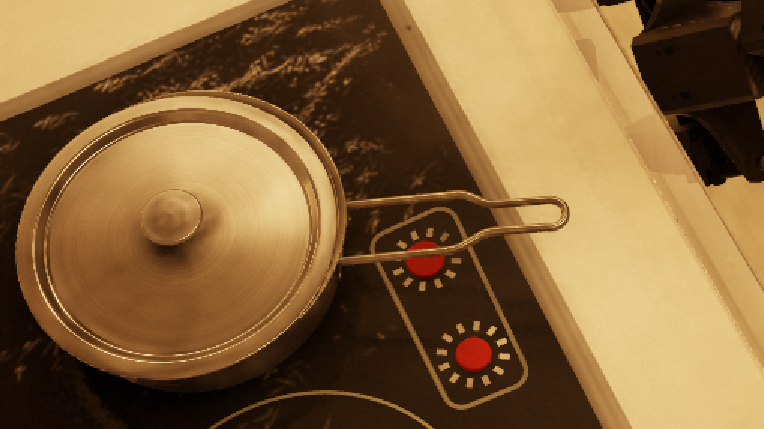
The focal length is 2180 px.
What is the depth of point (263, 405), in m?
0.67
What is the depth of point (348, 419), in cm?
66.3
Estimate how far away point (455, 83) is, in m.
0.73
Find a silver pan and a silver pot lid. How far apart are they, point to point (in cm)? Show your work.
Silver pan: at (248, 372), depth ≈ 66.2 cm
Silver pot lid: at (126, 233), depth ≈ 66.8 cm
Offset in the image plane ≈ 5.7 cm
Depth offset = 66.8 - 66.2 = 0.6 cm
Total distance = √(offset in the image plane² + depth offset²) = √(5.7² + 0.6²) = 5.7 cm
